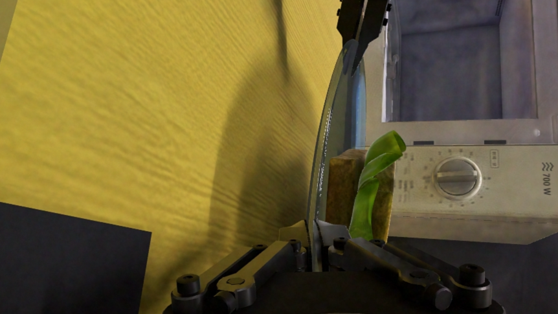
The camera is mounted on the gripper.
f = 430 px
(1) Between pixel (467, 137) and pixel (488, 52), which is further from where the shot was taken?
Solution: Pixel (488, 52).
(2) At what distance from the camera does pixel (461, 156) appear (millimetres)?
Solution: 482mm.
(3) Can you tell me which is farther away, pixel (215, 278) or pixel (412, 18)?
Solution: Pixel (412, 18).
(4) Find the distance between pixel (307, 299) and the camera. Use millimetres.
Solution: 122mm.
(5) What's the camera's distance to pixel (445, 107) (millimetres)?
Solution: 800mm.
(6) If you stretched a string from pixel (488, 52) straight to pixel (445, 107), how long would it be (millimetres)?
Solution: 123mm.
